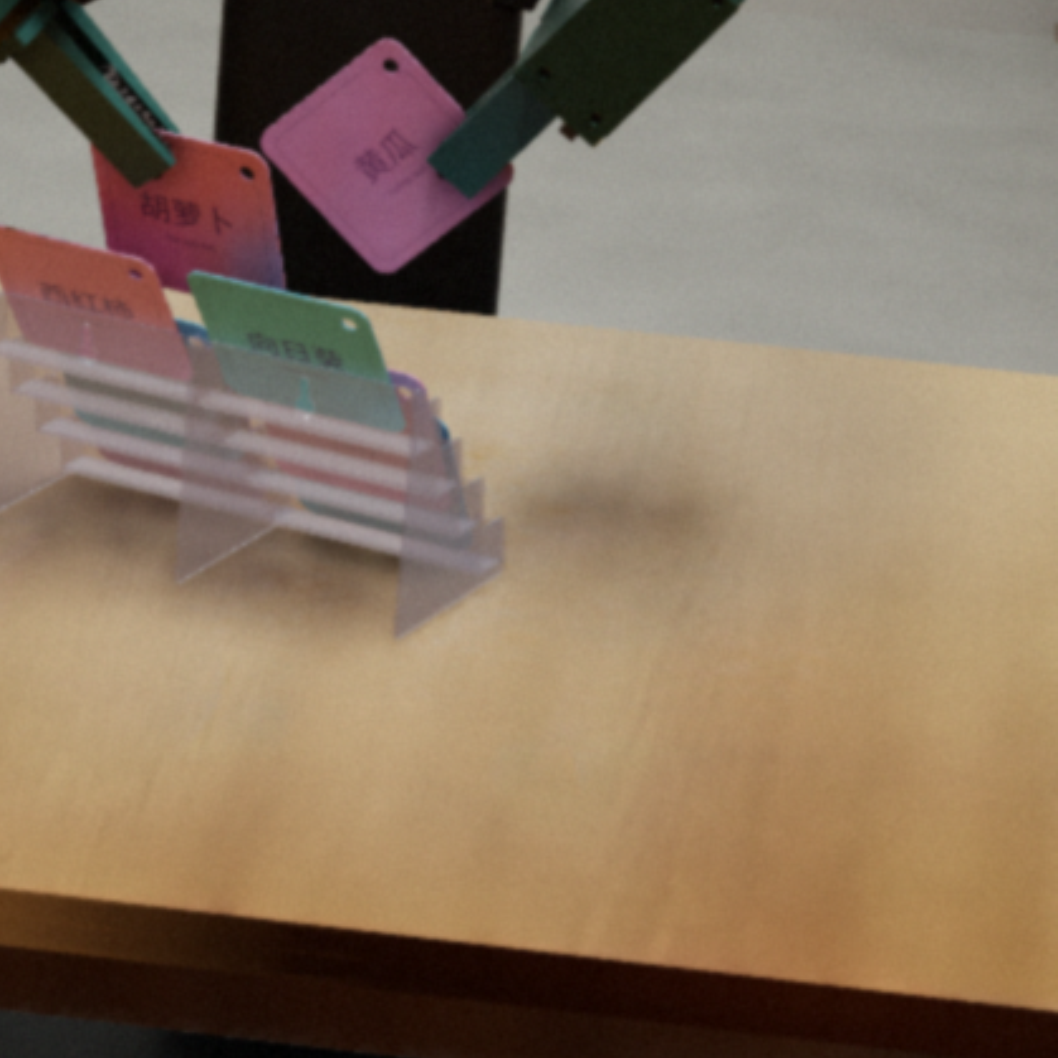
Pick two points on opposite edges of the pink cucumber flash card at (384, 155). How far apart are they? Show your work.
Real size ≈ 8.0 cm
Endpoints: (321, 85), (451, 229)
Size in the image = √((451 - 321)² + (229 - 85)²) = 194 px
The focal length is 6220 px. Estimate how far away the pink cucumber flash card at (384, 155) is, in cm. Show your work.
Distance from the camera = focal length × real size / size in the image = 6220 × 8.0 / 194 = 256.5 cm
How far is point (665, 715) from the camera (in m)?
2.404
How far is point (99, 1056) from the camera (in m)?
2.930
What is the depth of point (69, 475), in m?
2.610
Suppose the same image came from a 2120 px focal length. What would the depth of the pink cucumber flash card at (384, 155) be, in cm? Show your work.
Distance from the camera = focal length × real size / size in the image = 2120 × 8.0 / 194 = 87.4 cm
